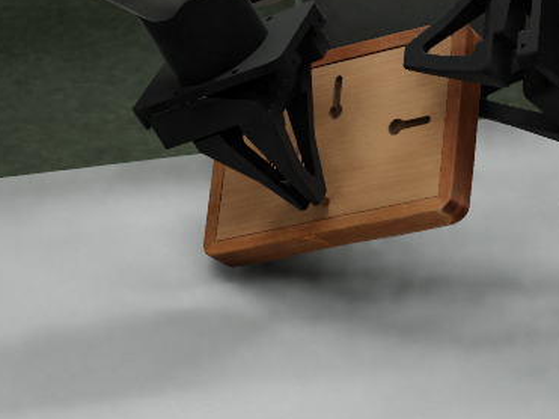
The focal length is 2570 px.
The point at column 30, row 297 appears at a camera distance of 1.48m.
The point at column 255, row 330 sits 1.44m from the camera.
The point at column 143, row 284 has a depth from the camera of 1.49m.
The photo places the point at column 261, row 342 at a depth of 1.43m.
